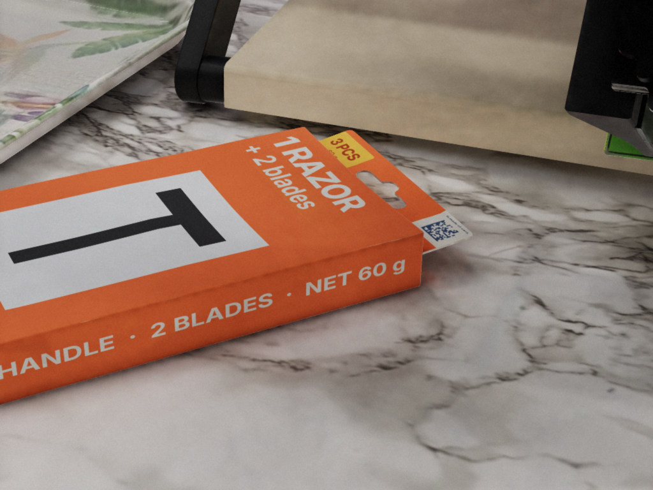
Operator: What's the depth of the orange shaving razor box near (x=165, y=235) in this frame?
Robot: 44.2 cm
Operator: Camera distance of pixel (x=262, y=332)?
Robot: 43.3 cm
Operator: distance from camera to pixel (x=235, y=289)?
Robot: 41.7 cm
Operator: Please tell me the depth of pixel (x=91, y=138) as seen from the camera.
Robot: 56.4 cm
Operator: how far away is pixel (x=8, y=197) from the camera in this shot
Robot: 46.3 cm
Operator: Distance from camera: which is greater, pixel (x=575, y=240) or pixel (x=338, y=406)?
Robot: Pixel (x=575, y=240)
Operator: Please report the distance between the lens and pixel (x=166, y=76).
Robot: 62.7 cm
Operator: How far from pixel (x=262, y=332) is the orange shaving razor box near (x=165, y=235)?
Robot: 5.1 cm
